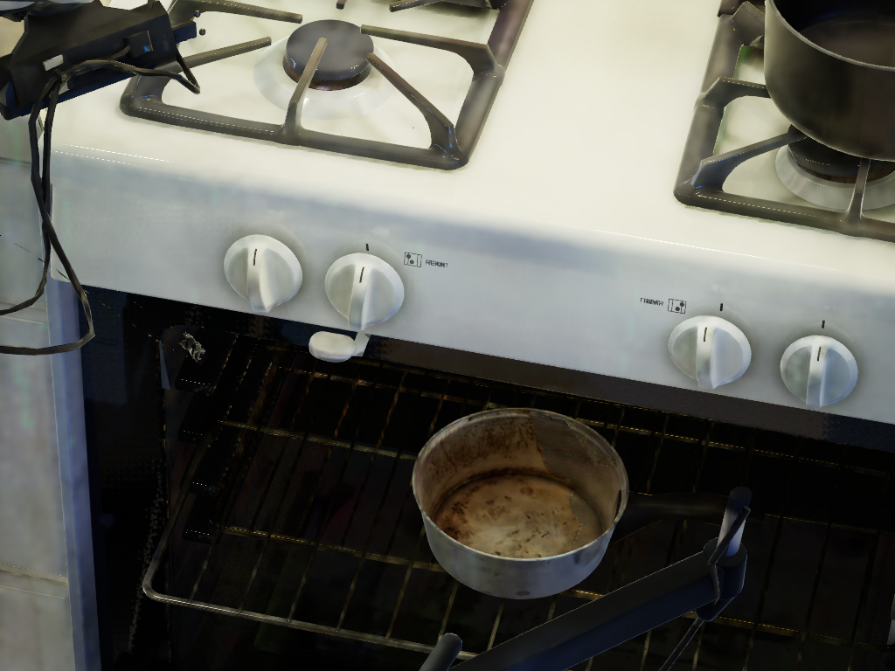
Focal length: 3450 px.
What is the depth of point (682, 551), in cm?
301.8
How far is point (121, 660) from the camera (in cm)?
288.1
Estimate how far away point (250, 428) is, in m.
2.755
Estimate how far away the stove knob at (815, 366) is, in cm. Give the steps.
True size: about 5.5 cm
Edge pixels: (792, 343), (846, 397)
Size in pixels = sqrt((846 - 792)^2 + (397 - 343)^2) = 76 px
Depth = focal length * true size / size in pixels = 3450 * 5.5 / 76 = 249.7 cm
